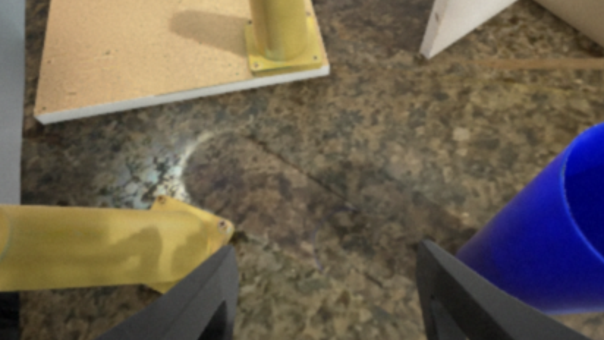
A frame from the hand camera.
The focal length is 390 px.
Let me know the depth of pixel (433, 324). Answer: ~9.7cm
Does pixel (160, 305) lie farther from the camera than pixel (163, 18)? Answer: No
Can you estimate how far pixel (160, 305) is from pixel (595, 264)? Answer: ~12.9cm
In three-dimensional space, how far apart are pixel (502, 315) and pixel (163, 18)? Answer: ~38.5cm
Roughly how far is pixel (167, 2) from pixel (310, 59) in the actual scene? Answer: ~16.1cm
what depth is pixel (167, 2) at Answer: ~38.0cm
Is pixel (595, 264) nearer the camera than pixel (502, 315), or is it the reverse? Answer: Pixel (502, 315)
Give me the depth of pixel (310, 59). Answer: ~33.0cm
